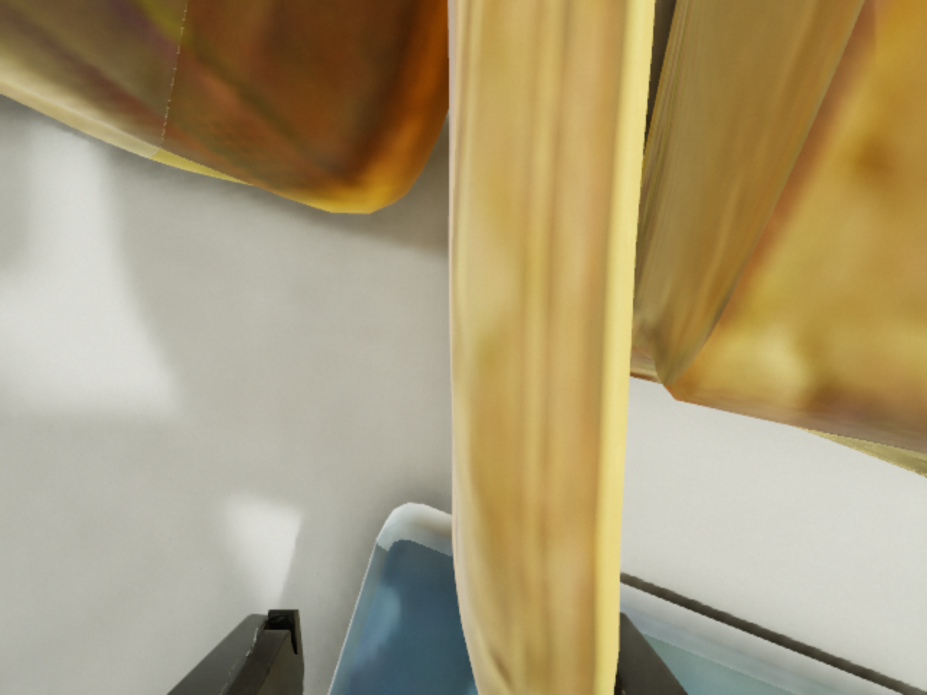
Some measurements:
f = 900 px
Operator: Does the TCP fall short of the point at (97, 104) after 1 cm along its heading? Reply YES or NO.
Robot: YES
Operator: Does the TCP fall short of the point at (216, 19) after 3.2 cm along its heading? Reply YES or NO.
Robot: NO
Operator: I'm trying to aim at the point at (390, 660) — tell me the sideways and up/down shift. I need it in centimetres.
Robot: Left by 0.7 cm, down by 1.7 cm
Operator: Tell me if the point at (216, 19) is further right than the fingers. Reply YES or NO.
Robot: NO
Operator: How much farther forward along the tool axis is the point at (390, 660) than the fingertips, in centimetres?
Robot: Around 1.5 cm
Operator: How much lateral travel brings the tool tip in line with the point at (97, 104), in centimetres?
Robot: Left by 3.4 cm
